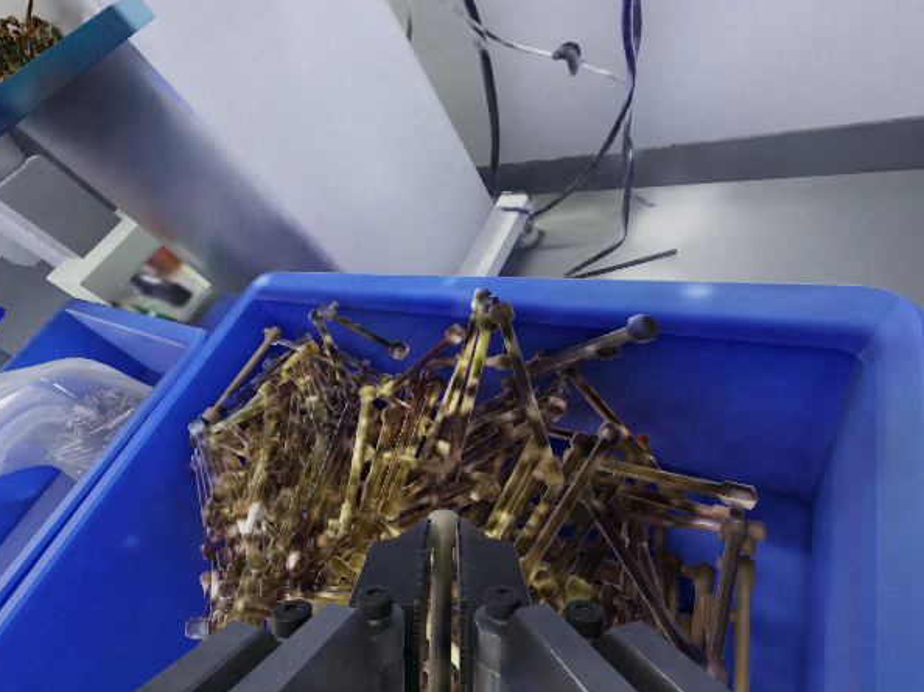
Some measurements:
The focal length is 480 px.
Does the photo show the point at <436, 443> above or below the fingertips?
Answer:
Above.
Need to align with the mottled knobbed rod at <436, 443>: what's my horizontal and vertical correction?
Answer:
0.5 centimeters to the left; 0.7 centimeters up.
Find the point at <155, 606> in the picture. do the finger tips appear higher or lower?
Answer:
Higher.
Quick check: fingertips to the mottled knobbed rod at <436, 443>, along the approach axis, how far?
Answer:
7.4 centimeters.
